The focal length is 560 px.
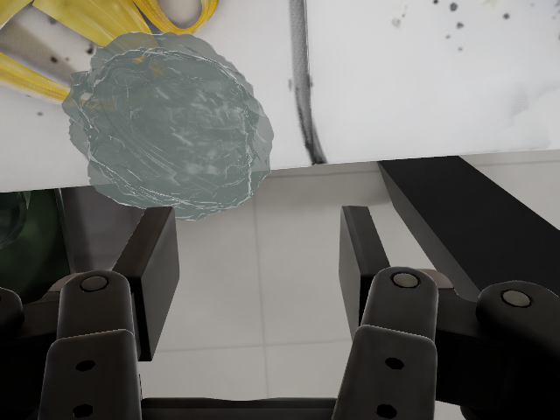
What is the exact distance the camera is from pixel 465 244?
77.3 centimetres

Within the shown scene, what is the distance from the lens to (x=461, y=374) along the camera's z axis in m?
0.101

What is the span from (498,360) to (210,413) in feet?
0.170

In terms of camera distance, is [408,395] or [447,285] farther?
[447,285]

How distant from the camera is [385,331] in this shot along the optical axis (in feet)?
0.268

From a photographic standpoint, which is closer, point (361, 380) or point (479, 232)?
point (361, 380)

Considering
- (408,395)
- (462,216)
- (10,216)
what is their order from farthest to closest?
(10,216)
(462,216)
(408,395)

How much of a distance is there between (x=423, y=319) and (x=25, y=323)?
70mm

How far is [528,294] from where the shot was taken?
0.326ft

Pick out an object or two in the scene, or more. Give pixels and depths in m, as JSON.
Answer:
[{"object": "grey-green crumpled blob", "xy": [178, 102], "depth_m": 0.327}]

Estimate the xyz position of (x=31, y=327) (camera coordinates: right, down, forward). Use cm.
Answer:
(-4.4, 2.1, 10.0)

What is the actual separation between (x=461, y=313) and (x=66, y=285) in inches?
2.87

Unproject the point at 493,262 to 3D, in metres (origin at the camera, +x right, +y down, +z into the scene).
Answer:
(0.269, 0.066, 0.708)

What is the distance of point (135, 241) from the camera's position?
0.418 feet

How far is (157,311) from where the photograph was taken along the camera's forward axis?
12.6cm

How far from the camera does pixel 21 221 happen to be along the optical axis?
3.123 ft

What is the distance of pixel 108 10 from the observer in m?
0.341

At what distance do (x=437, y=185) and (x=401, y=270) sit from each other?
919 mm
